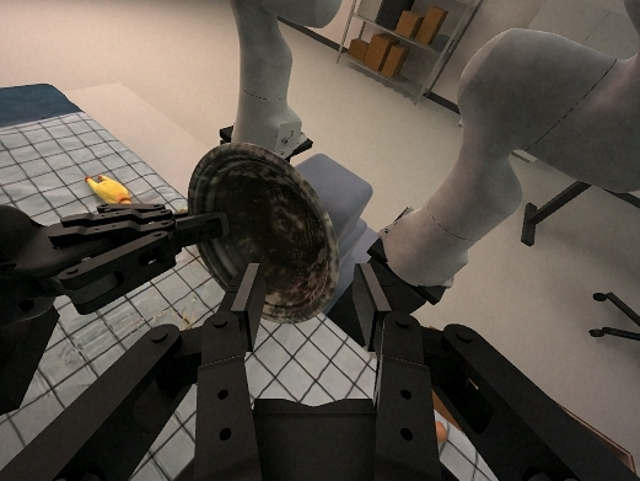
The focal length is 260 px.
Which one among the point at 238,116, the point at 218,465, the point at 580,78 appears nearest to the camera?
the point at 218,465

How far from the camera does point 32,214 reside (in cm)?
40.3

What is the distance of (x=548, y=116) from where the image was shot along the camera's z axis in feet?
0.987

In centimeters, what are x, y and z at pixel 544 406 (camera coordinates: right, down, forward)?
(5.6, 4.1, 6.8)

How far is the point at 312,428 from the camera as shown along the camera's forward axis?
0.199ft

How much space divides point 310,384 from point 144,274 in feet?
1.007

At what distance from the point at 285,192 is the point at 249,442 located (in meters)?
0.164

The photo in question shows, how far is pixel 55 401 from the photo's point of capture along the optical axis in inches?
11.10

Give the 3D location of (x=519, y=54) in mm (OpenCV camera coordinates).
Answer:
(221, -208, 299)

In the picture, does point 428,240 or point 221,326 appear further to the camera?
point 428,240

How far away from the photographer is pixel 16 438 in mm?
256

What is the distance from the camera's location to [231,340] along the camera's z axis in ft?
0.266

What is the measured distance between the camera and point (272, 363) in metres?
0.378

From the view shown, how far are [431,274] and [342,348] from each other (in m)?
0.232

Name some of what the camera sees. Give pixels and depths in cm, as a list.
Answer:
- yellow rubber chicken (114, 190): 44.8 cm
- bowl (262, 206): 21.2 cm

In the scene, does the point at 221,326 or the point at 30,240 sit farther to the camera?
the point at 30,240

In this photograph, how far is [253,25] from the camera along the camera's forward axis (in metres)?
0.469

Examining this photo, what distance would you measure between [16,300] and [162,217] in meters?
0.092
